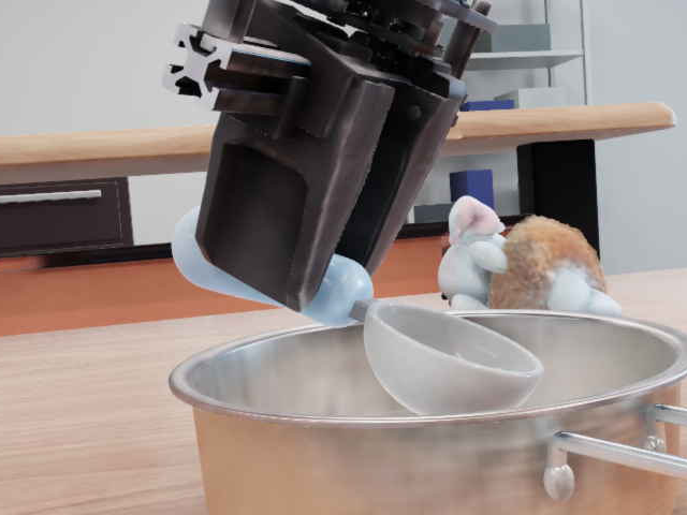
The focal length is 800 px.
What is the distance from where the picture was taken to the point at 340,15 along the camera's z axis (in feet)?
0.429

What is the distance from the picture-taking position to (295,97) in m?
0.131

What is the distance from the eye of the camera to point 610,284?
459mm

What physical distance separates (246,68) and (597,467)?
0.255 ft

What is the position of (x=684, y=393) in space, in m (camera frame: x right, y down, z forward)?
(0.095, 0.038, 0.220)

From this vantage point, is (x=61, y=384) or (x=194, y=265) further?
(x=61, y=384)

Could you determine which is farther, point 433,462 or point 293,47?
point 293,47

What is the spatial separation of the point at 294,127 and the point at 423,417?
0.055 metres

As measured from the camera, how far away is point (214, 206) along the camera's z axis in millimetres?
153

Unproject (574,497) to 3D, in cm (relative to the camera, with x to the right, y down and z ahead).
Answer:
(3.3, 3.5, 11.4)

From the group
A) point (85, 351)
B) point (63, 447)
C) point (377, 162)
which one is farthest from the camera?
point (85, 351)

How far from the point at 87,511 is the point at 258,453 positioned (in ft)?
0.209

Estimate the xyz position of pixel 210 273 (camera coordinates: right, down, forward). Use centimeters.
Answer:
(-2.8, 0.3, 16.8)

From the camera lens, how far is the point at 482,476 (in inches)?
4.36

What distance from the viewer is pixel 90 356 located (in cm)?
35.0

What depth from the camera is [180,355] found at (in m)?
0.336

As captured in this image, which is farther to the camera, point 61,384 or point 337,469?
point 61,384

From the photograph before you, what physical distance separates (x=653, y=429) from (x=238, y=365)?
0.294 feet

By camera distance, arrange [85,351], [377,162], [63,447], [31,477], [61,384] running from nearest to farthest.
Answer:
[377,162] → [31,477] → [63,447] → [61,384] → [85,351]

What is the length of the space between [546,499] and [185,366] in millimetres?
75

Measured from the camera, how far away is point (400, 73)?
16.9 cm

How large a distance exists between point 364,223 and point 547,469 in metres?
0.074

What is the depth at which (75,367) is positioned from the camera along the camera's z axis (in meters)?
0.327
